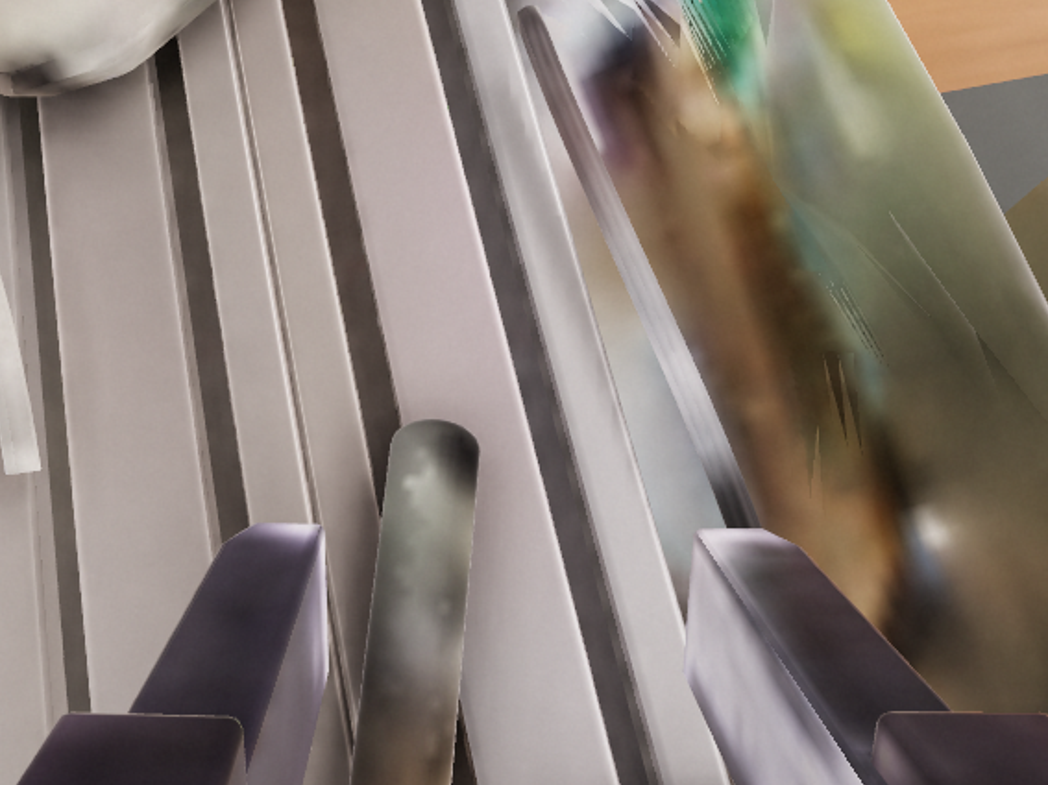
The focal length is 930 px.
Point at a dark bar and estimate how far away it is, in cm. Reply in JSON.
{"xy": [409, 632], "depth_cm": 14.2}
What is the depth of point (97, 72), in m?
0.180
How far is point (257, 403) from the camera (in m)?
0.170
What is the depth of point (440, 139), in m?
0.190
